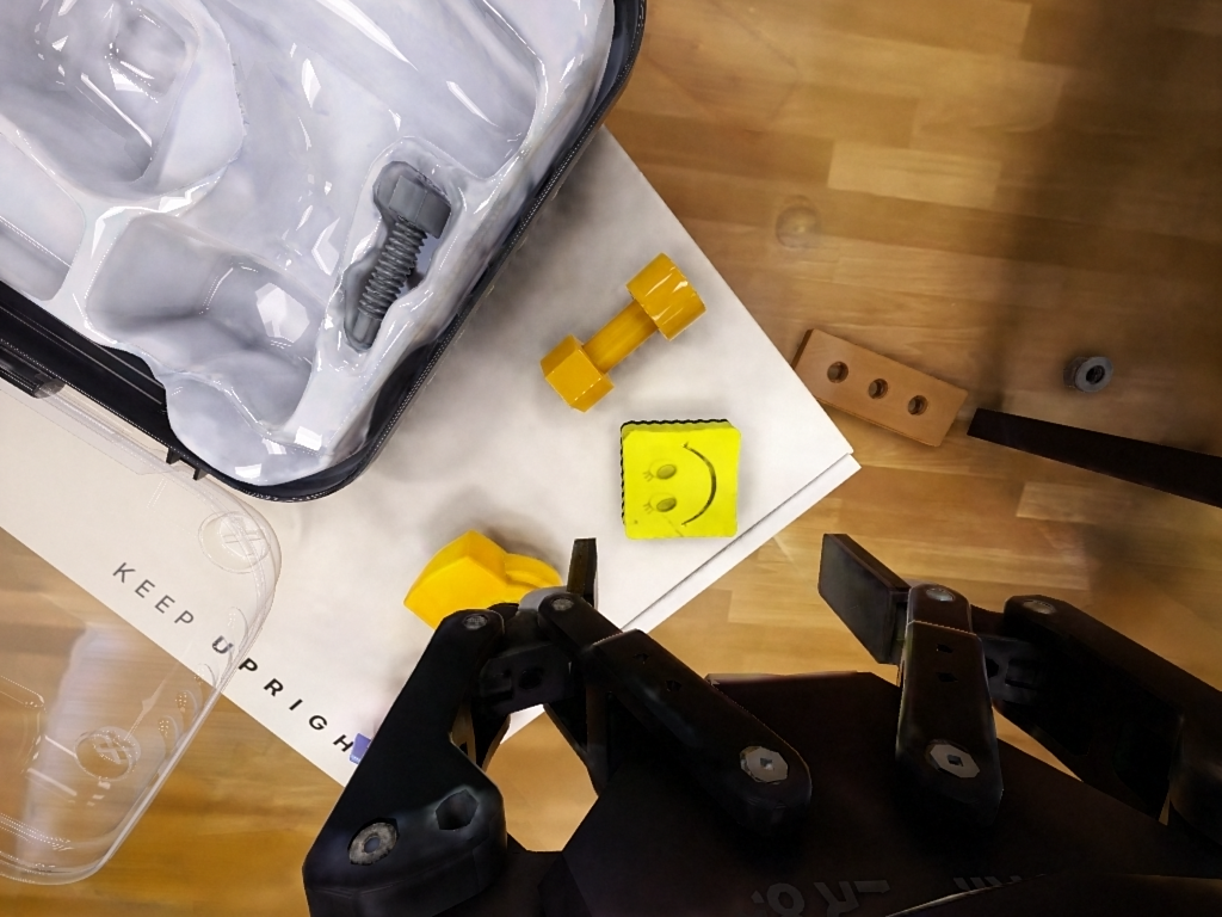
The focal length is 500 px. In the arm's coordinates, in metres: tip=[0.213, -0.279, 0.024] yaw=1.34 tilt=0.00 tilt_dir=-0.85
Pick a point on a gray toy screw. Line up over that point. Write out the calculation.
Gray toy screw: pixel (425, 205)
Going straight down, the gripper lands at: (680, 501)
Offset right in the image ~ -0.086 m
Offset up in the image ~ 0.110 m
Image right, in the arm's axes = (cos(yaw), sin(yaw)) = (cos(1.34), sin(1.34)) = (0.229, 0.973)
Image up, in the arm's axes = (-sin(yaw), cos(yaw)) = (-0.973, 0.229)
Move = offset right * image right + offset up * image up = -0.086 * (0.229, 0.973) + 0.110 * (-0.973, 0.229) = (-0.127, -0.058) m
New position = tip + move = (0.213, -0.279) + (-0.127, -0.058) = (0.086, -0.337) m
Length of the move = sqrt((-0.127)**2 + (-0.058)**2) = 0.140 m
Lined up before moving (within 0.02 m)? 0.140 >= 0.02, so no
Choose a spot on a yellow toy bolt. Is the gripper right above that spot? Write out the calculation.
Yellow toy bolt: pixel (562, 365)
Going straight down, the gripper lands at: (680, 501)
Offset right in the image ~ -0.049 m
Offset up in the image ~ 0.059 m
Image right, in the arm's axes = (cos(yaw), sin(yaw)) = (cos(1.34), sin(1.34)) = (0.229, 0.973)
Image up, in the arm's axes = (-sin(yaw), cos(yaw)) = (-0.973, 0.229)
Move = offset right * image right + offset up * image up = -0.049 * (0.229, 0.973) + 0.059 * (-0.973, 0.229) = (-0.069, -0.034) m
New position = tip + move = (0.213, -0.279) + (-0.069, -0.034) = (0.144, -0.313) m
Length of the move = sqrt((-0.069)**2 + (-0.034)**2) = 0.077 m
Lined up (within 0.02 m)? 0.077 >= 0.02, so no
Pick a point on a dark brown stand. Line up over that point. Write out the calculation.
Dark brown stand: pixel (1072, 445)
Going straight down, the gripper lands at: (680, 501)
Offset right in the image ~ 0.223 m
Offset up in the image ~ 0.006 m
Image right, in the arm's axes = (cos(yaw), sin(yaw)) = (cos(1.34), sin(1.34)) = (0.229, 0.973)
Image up, in the arm's axes = (-sin(yaw), cos(yaw)) = (-0.973, 0.229)
Move = offset right * image right + offset up * image up = 0.223 * (0.229, 0.973) + 0.006 * (-0.973, 0.229) = (0.045, 0.218) m
New position = tip + move = (0.213, -0.279) + (0.045, 0.218) = (0.258, -0.061) m
Length of the move = sqrt(0.045**2 + 0.218**2) = 0.223 m
Lined up before moving (within 0.02 m)? 0.223 >= 0.02, so no
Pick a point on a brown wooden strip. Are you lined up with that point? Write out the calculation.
Brown wooden strip: pixel (889, 407)
Going straight down, the gripper lands at: (680, 501)
Offset right in the image ~ 0.159 m
Offset up in the image ~ 0.018 m
Image right, in the arm's axes = (cos(yaw), sin(yaw)) = (cos(1.34), sin(1.34)) = (0.229, 0.973)
Image up, in the arm's axes = (-sin(yaw), cos(yaw)) = (-0.973, 0.229)
Move = offset right * image right + offset up * image up = 0.159 * (0.229, 0.973) + 0.018 * (-0.973, 0.229) = (0.019, 0.159) m
New position = tip + move = (0.213, -0.279) + (0.019, 0.159) = (0.232, -0.120) m
Length of the move = sqrt(0.019**2 + 0.159**2) = 0.160 m
Lined up (within 0.02 m)? 0.160 >= 0.02, so no
